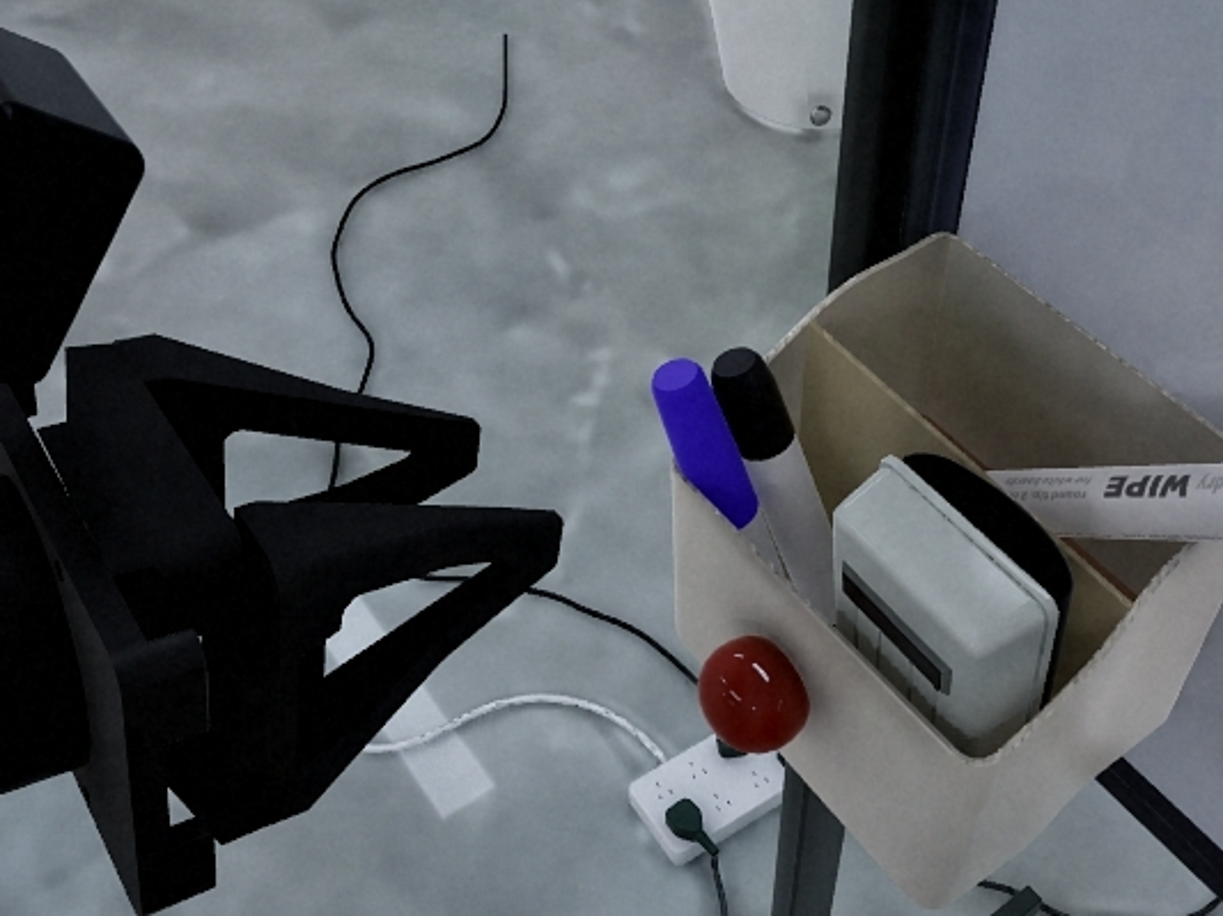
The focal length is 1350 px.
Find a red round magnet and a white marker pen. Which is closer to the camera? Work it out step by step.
Red round magnet: at (744, 705), depth ≈ 33.5 cm
White marker pen: at (1187, 501), depth ≈ 29.3 cm
Depths: 29.3 < 33.5
Closer: white marker pen
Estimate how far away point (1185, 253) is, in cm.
31.5
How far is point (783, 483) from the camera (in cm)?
36.4
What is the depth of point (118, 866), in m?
0.247
